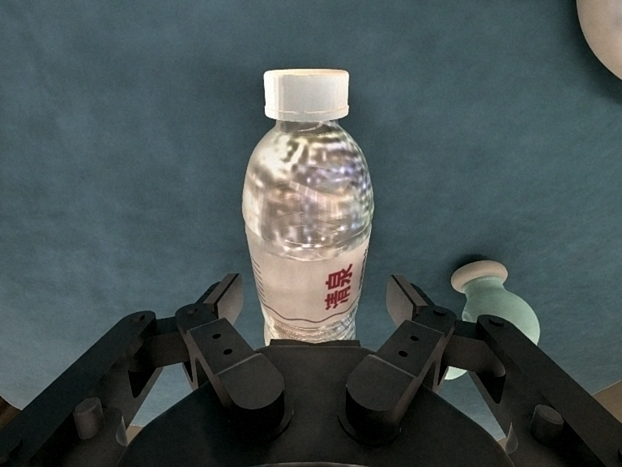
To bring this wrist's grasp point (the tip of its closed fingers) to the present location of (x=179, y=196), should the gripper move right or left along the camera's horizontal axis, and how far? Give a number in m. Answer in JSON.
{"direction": "left", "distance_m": 0.081}

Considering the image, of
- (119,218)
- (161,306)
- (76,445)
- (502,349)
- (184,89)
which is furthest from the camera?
(161,306)

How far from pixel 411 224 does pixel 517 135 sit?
0.226 ft

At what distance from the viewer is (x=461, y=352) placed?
0.096m

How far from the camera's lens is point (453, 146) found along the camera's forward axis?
133mm

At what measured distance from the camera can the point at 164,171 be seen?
142mm

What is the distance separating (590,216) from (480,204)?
7.2cm

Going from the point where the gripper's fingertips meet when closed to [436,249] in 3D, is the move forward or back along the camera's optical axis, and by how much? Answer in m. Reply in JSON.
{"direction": "forward", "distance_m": 0.020}

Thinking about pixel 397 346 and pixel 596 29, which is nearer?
pixel 397 346

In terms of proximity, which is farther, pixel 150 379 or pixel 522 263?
pixel 522 263

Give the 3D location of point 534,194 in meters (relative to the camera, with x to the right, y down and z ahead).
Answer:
(0.132, -0.023, 0.148)

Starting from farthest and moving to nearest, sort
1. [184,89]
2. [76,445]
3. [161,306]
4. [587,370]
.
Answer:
1. [587,370]
2. [161,306]
3. [184,89]
4. [76,445]

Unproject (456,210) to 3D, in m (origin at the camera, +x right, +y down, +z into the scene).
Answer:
(0.090, -0.014, 0.155)

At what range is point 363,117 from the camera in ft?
0.410

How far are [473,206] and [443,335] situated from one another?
104 mm

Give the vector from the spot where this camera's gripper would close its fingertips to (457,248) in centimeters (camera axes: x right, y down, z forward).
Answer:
(9.8, -2.1, 1.9)

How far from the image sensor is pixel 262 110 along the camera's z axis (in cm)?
12.3

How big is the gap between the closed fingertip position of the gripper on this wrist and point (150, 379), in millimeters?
89

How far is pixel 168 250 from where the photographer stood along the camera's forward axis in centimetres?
17.5

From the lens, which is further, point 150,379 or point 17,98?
point 17,98

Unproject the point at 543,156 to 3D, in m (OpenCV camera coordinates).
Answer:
(0.125, -0.041, 0.136)

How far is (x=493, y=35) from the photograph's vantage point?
0.106m

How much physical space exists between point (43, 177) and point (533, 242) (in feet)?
1.008

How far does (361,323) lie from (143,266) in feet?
0.593

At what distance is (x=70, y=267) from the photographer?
0.608 ft

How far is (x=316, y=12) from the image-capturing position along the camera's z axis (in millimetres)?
102

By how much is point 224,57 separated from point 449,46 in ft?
0.322
